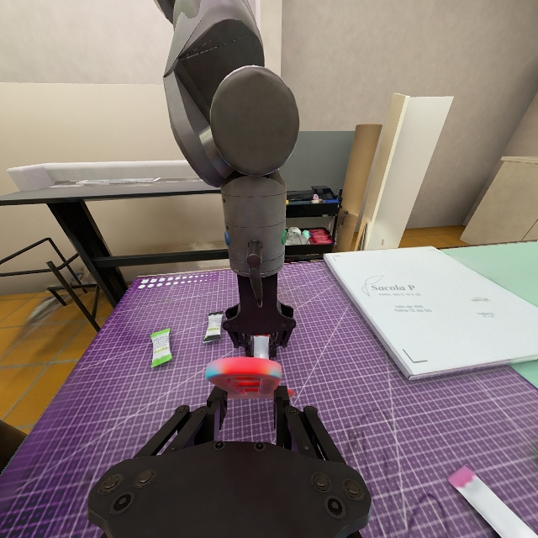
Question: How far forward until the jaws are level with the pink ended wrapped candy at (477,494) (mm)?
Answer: Approximately 36 millimetres

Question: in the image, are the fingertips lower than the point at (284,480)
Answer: No

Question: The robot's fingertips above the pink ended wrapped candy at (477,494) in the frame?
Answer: Yes

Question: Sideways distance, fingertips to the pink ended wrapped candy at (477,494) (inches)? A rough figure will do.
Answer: Right: 7 inches

